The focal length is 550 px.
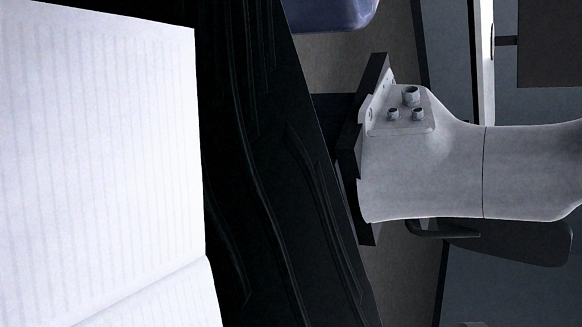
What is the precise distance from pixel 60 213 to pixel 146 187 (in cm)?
6.3

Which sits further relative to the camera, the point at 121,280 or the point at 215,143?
the point at 215,143

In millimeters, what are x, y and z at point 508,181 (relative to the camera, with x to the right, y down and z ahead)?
(237, 20, 600)

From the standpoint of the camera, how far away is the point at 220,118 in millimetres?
390

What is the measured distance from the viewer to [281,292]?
49.6 centimetres

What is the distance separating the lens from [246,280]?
43.3 centimetres

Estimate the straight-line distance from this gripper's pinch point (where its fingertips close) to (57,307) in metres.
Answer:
0.150

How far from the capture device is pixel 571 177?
1.878 feet

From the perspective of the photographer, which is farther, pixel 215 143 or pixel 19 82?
pixel 215 143

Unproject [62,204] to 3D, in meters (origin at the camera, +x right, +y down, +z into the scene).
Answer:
(-0.105, 0.019, 0.253)

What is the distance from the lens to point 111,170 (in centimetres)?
28.2

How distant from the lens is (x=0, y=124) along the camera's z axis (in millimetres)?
223

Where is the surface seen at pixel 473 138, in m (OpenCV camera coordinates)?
(0.208, -0.028, 0.629)

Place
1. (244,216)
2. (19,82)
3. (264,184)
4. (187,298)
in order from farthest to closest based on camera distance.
(264,184), (244,216), (187,298), (19,82)

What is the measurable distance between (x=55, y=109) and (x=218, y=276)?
18.6cm

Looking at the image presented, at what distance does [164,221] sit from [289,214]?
0.651ft

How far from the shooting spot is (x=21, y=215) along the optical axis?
0.762 ft

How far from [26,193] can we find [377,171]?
0.464m

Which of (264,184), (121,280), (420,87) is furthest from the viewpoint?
(420,87)

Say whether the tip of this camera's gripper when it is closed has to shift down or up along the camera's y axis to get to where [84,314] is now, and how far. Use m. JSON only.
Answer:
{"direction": "down", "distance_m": 0.024}

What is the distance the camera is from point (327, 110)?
2.341 ft

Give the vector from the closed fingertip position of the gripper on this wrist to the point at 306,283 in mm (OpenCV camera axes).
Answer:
(18, 71, 409)

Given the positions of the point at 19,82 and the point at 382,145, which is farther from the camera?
the point at 382,145

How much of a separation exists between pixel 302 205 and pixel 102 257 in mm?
280

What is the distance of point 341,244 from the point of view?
0.657 metres

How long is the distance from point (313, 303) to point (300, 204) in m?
0.114

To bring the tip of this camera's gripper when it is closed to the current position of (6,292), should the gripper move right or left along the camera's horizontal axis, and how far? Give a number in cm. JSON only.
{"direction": "left", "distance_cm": 11.5}
